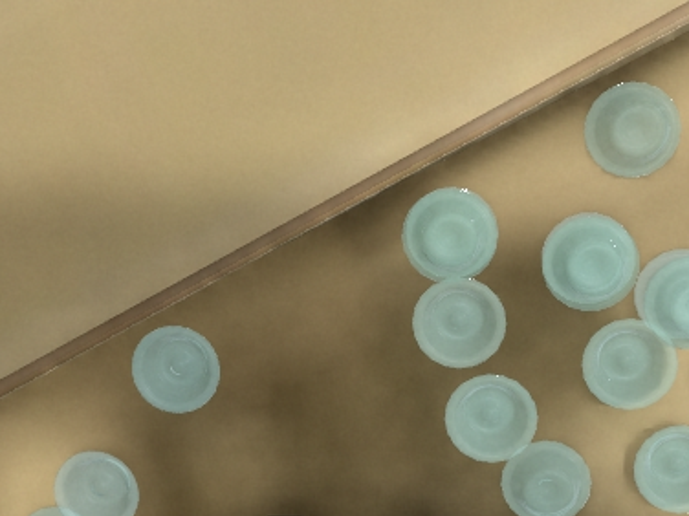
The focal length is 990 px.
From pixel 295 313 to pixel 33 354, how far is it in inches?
1.88

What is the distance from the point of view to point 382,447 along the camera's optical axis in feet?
0.51

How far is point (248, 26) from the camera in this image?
10.7 cm

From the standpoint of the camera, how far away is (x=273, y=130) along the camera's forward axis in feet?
0.35

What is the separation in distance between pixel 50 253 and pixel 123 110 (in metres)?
0.02

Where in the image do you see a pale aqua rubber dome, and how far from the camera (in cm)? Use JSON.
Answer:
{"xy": [165, 361], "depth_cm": 15.4}

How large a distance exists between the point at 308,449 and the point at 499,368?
0.107 ft

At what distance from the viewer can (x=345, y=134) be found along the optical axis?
107mm

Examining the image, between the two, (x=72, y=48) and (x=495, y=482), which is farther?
(x=495, y=482)

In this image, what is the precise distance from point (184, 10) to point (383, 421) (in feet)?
0.24

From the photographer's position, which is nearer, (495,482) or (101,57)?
(101,57)

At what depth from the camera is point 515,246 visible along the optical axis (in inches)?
5.82

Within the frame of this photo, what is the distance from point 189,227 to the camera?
0.363ft

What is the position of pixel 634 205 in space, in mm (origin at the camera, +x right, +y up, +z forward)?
(43, 8, 145)

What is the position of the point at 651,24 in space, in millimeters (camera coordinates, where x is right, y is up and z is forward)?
(32, 24, 102)

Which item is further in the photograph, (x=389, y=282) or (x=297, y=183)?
(x=389, y=282)

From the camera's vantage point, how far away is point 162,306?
0.11 metres

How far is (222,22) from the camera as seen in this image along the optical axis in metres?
0.11
